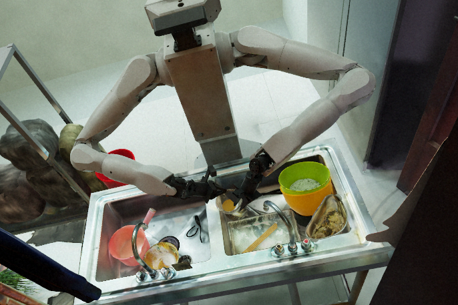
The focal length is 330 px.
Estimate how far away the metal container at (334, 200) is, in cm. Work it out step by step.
Physical size ≈ 12.7 cm
Opposite edges: (315, 210), (343, 229)
Size in the image = √((343 - 315)² + (229 - 210)²) = 34 px
Distance = focal length × physical size / size in the image = 330 × 12.7 / 34 = 123.3 cm
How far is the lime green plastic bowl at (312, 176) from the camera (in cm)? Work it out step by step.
Physical size ≈ 21.4 cm
Opposite edges: (279, 184), (329, 171)
Size in the image = √((329 - 279)² + (184 - 171)²) = 52 px
Distance = focal length × physical size / size in the image = 330 × 21.4 / 52 = 135.8 cm
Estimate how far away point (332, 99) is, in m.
1.124
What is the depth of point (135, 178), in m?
1.274
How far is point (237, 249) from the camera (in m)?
1.485
